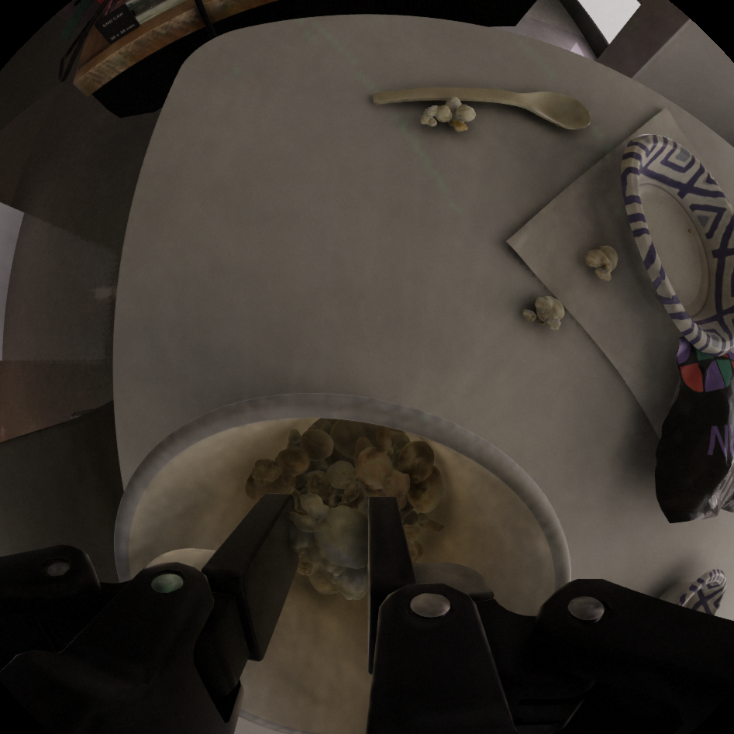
the cream spoon at (x=566, y=105) distance from viewpoint (mm) = 149
measured depth of the point at (x=453, y=421) (mm) = 156
camera depth of the black popcorn snack bag at (x=705, y=419) (mm) = 110
dist the white blue patterned bowl at (x=687, y=218) to the cream spoon at (x=566, y=105) (mm) = 127
farther target (the white blue patterned bowl at (x=687, y=218), the point at (x=499, y=629)) = white blue patterned bowl at (x=687, y=218)
measured depth of the point at (x=357, y=381) (mm) = 157
farther target (the point at (x=721, y=478), the point at (x=594, y=163)) = point at (x=594, y=163)
the point at (x=511, y=93) depth (mm) = 144
